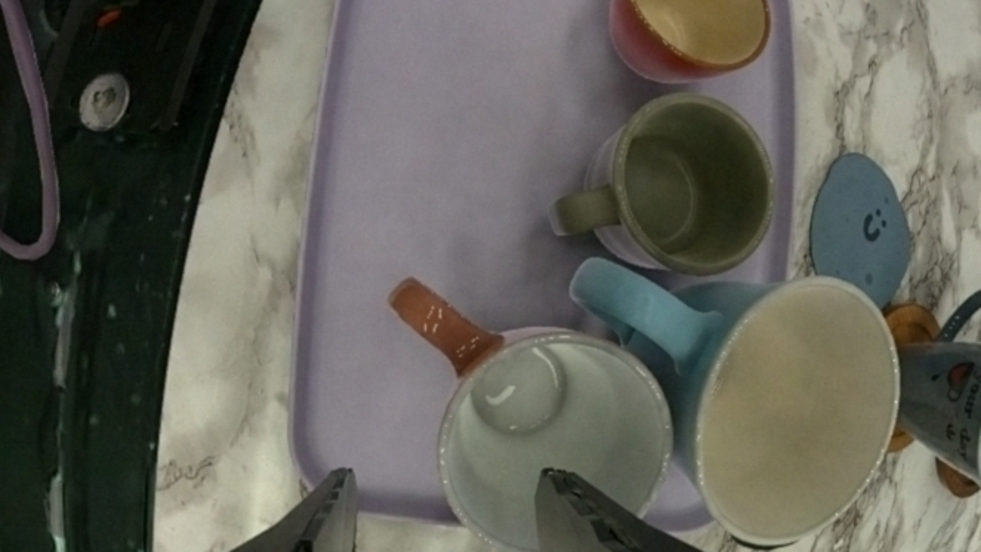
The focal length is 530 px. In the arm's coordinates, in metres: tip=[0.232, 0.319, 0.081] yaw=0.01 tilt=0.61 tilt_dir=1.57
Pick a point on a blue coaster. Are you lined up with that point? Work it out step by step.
Blue coaster: at (842, 228)
Going straight down, the gripper lands at: (456, 413)
Error right in the image: about 0.208 m
Error up in the image: about 0.067 m
Image right, in the arm's axes = (cos(yaw), sin(yaw)) = (cos(0.01), sin(0.01)) = (1.000, 0.010)
Image up, in the arm's axes = (-sin(yaw), cos(yaw)) = (-0.010, 1.000)
Move = error right * image right + error up * image up = 0.208 * (1.000, 0.010) + 0.067 * (-0.010, 1.000) = (0.207, 0.069) m
Goal = tip + move = (0.232, 0.319) + (0.207, 0.069) = (0.439, 0.388) m
Distance to move = sqrt(0.207^2 + 0.069^2) = 0.218 m
Lined up (within 0.02 m)? 0.218 >= 0.02, so no
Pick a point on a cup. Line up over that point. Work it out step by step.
Cup: at (601, 423)
Going straight down, the gripper lands at: (456, 413)
Error right in the image: about 0.055 m
Error up in the image: about -0.017 m
Image right, in the arm's axes = (cos(yaw), sin(yaw)) = (cos(0.01), sin(0.01)) = (1.000, 0.010)
Image up, in the arm's axes = (-sin(yaw), cos(yaw)) = (-0.010, 1.000)
Move = error right * image right + error up * image up = 0.055 * (1.000, 0.010) + (-0.017) * (-0.010, 1.000) = (0.055, -0.016) m
Goal = tip + move = (0.232, 0.319) + (0.055, -0.016) = (0.287, 0.303) m
Distance to move = sqrt(0.055^2 + (-0.016)^2) = 0.057 m
Lined up already (within 0.02 m)? 0.057 >= 0.02, so no
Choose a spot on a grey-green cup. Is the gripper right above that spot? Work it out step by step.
Grey-green cup: at (691, 188)
Going straight down, the gripper lands at: (456, 413)
Error right in the image: about 0.108 m
Error up in the image: about 0.077 m
Image right, in the arm's axes = (cos(yaw), sin(yaw)) = (cos(0.01), sin(0.01)) = (1.000, 0.010)
Image up, in the arm's axes = (-sin(yaw), cos(yaw)) = (-0.010, 1.000)
Move = error right * image right + error up * image up = 0.108 * (1.000, 0.010) + 0.077 * (-0.010, 1.000) = (0.107, 0.078) m
Goal = tip + move = (0.232, 0.319) + (0.107, 0.078) = (0.339, 0.397) m
Distance to move = sqrt(0.107^2 + 0.078^2) = 0.132 m
Lined up (within 0.02 m)? 0.132 >= 0.02, so no
